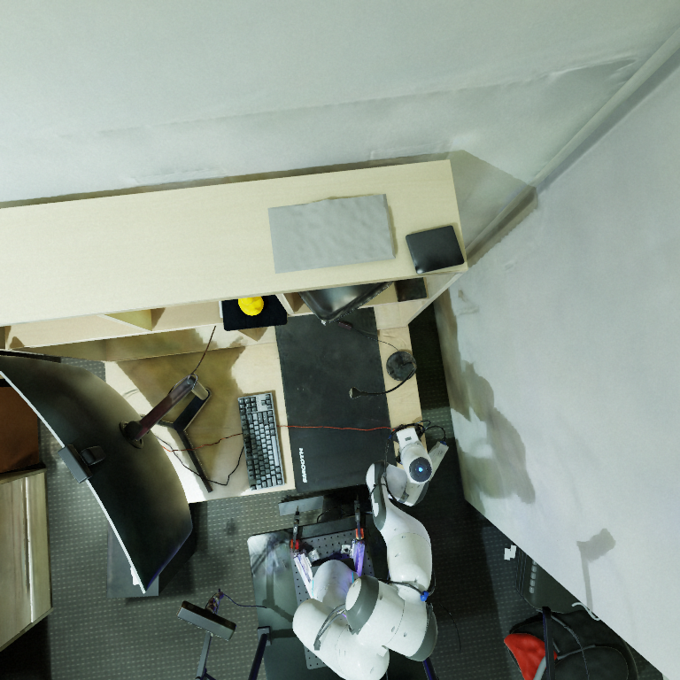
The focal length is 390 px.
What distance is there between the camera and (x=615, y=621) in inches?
40.82

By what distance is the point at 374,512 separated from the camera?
109.5cm

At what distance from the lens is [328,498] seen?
2.15 meters

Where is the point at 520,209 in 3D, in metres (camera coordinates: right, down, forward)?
(0.576, -0.417, 1.241)

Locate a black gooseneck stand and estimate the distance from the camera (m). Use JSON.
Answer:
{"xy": [406, 373], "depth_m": 1.534}

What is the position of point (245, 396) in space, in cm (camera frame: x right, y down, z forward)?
(-37.4, 22.3, 153.9)

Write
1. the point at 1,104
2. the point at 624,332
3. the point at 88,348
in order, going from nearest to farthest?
the point at 1,104
the point at 624,332
the point at 88,348

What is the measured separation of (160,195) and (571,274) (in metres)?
1.03

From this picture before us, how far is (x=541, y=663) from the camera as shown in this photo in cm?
187.4

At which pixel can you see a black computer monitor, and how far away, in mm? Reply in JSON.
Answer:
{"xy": [87, 403], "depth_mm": 1096}

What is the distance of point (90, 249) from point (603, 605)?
1.58 meters

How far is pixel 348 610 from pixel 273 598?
0.78 metres

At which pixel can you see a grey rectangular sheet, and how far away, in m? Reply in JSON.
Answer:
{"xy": [326, 227], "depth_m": 0.816}

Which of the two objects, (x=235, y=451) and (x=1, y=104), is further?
(x=235, y=451)

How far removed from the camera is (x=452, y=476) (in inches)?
88.66

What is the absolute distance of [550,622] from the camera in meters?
0.93

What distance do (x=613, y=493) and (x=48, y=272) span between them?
4.633ft

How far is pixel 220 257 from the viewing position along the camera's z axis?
817 millimetres

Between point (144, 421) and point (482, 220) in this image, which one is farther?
point (482, 220)

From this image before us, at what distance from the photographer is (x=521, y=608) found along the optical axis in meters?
2.17
